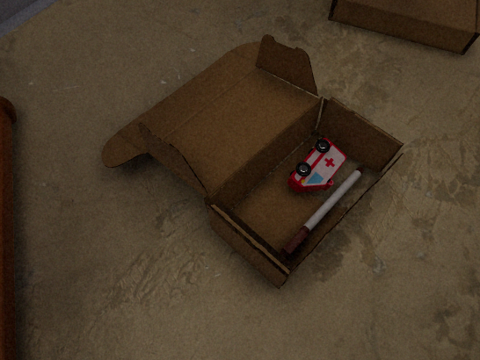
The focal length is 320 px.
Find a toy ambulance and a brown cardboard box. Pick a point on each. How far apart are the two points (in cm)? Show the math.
Toy ambulance: pixel (315, 178), depth: about 34.2 cm
Brown cardboard box: pixel (236, 135), depth: about 33.4 cm
Gap across the image: about 9.5 cm
Depth gap = 34.2 - 33.4 = 0.8 cm
Straight-line distance = sqrt(gap across the image^2 + depth gap^2) = sqrt(9.5^2 + 0.8^2) = 9.5 cm
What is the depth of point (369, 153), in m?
0.352
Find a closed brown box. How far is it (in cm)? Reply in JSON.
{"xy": [447, 5], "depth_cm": 46.5}
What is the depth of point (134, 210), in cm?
34.0
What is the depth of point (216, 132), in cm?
33.9
